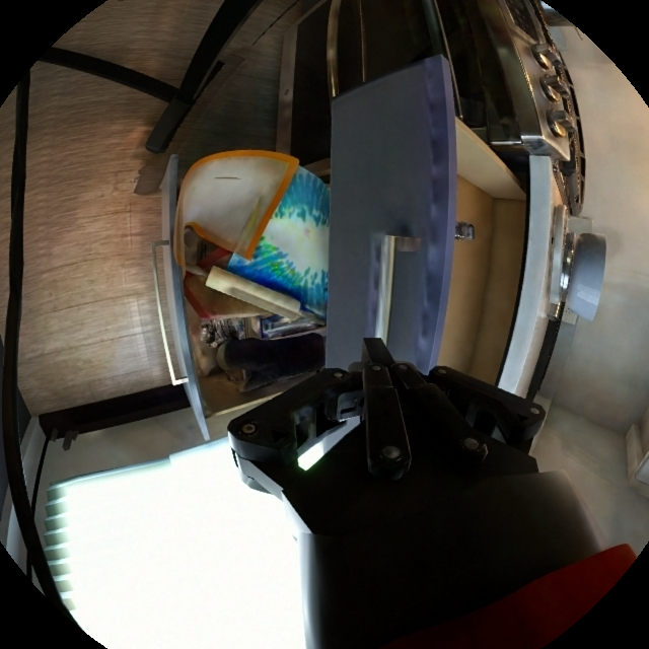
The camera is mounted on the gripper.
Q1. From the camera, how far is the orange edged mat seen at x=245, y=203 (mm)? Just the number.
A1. 615

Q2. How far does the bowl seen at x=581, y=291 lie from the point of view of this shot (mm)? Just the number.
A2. 316

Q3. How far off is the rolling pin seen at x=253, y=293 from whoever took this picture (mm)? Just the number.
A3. 689

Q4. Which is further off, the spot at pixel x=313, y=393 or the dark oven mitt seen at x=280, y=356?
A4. dark oven mitt seen at x=280, y=356

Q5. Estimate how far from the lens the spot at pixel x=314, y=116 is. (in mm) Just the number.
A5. 630

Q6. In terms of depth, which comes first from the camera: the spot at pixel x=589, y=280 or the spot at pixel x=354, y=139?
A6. spot at pixel x=354, y=139

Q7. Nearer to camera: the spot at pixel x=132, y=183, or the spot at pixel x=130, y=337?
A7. spot at pixel x=132, y=183

